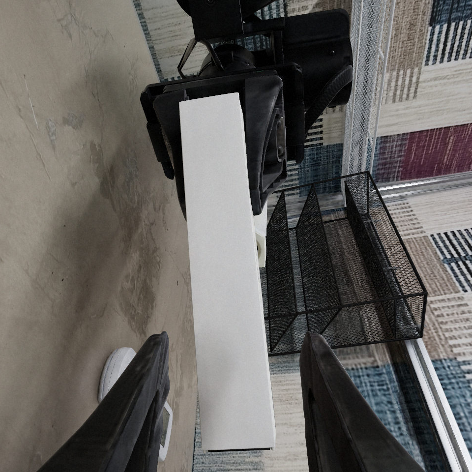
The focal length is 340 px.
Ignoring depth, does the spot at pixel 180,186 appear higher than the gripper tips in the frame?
Yes.
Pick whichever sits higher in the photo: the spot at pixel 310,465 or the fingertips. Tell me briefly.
The fingertips are higher in the photo.
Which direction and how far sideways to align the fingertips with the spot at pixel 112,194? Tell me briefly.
13.6cm left, more or less.
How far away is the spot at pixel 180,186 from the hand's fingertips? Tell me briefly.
Close to 8.7cm.
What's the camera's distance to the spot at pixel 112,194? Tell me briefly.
Depth: 36.6cm.
